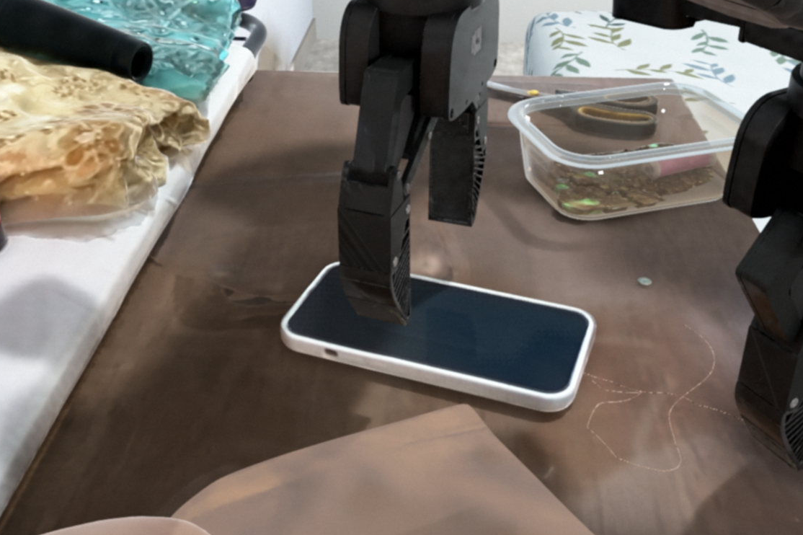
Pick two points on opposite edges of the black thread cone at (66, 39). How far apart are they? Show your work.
Real size: about 3.7 cm
Opposite edges: (57, 63), (77, 13)
Apparent size = sqrt((77 - 57)^2 + (63 - 13)^2) = 54 px
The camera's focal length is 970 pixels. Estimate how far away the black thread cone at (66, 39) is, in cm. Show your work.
Distance = focal length * real size / apparent size = 970 * 3.7 / 54 = 66.5 cm
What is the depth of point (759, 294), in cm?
36.9
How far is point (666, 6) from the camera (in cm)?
40.4
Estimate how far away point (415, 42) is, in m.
0.428
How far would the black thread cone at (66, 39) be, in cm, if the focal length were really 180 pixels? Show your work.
Distance = focal length * real size / apparent size = 180 * 3.7 / 54 = 12.3 cm
